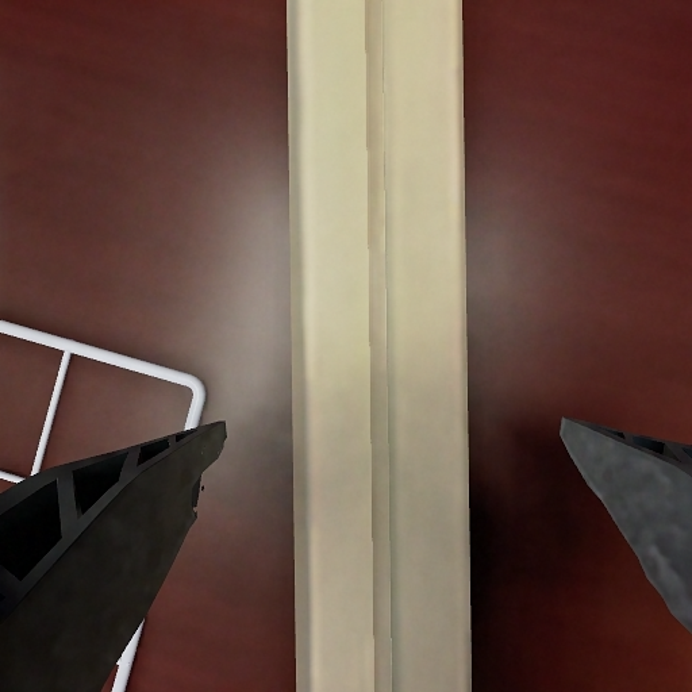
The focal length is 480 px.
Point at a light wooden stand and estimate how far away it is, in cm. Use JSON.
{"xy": [384, 149], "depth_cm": 14.2}
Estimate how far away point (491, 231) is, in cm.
16.2
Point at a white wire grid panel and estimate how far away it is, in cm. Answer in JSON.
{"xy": [198, 407], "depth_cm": 16.3}
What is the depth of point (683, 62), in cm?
15.9
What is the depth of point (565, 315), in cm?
16.1
